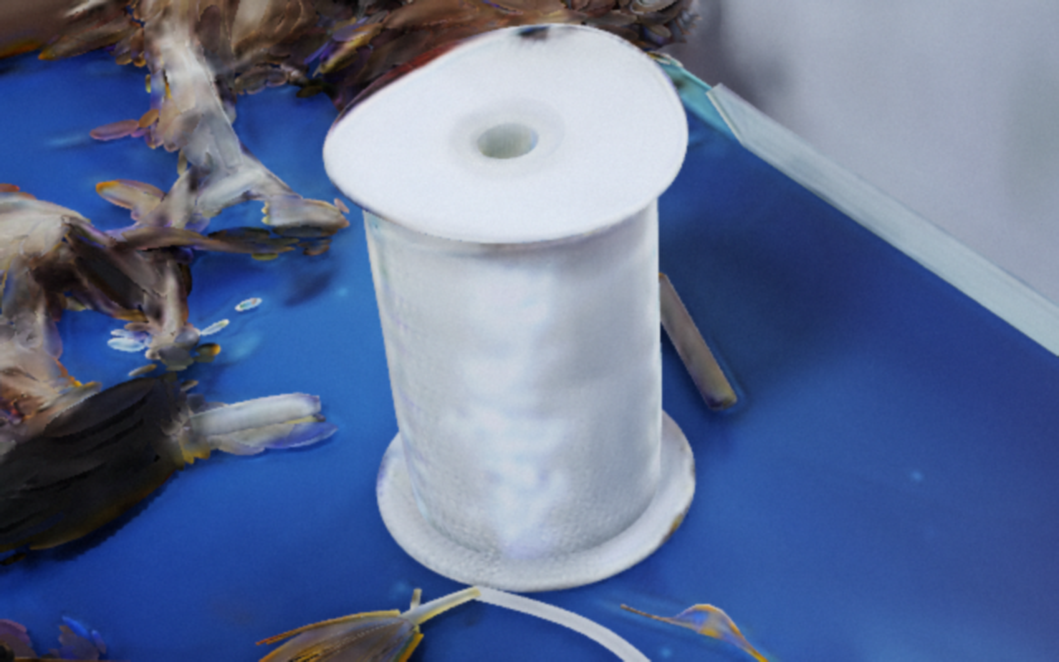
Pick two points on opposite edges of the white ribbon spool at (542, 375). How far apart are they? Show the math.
Physical size ≈ 15.6 cm
Edges: (488, 31), (576, 587)
Apparent size = √((576 - 488)² + (587 - 31)²) = 563 px
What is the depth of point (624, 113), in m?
0.494
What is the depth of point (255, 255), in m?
0.665
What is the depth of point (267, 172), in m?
0.702
